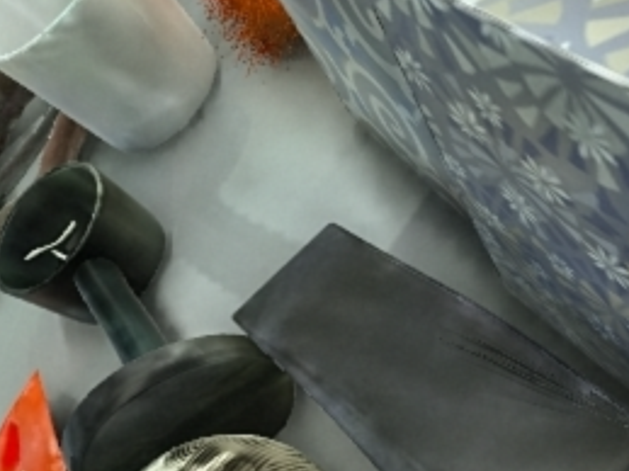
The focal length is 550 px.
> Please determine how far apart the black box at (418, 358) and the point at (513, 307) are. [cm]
5.8
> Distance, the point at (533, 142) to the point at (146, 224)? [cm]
22.7
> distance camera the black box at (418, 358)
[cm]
14.5
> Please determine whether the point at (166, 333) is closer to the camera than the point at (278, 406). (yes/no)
no
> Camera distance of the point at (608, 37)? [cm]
6.5
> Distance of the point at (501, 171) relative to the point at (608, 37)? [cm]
4.6
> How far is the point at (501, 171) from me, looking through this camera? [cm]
11.0
